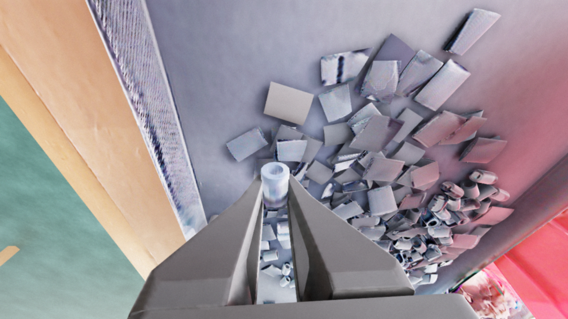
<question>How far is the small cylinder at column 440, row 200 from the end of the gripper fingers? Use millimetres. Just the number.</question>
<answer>196</answer>
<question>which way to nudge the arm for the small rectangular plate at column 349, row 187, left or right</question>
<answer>right</answer>
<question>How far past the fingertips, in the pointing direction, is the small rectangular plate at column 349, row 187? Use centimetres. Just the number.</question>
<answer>4.4</answer>
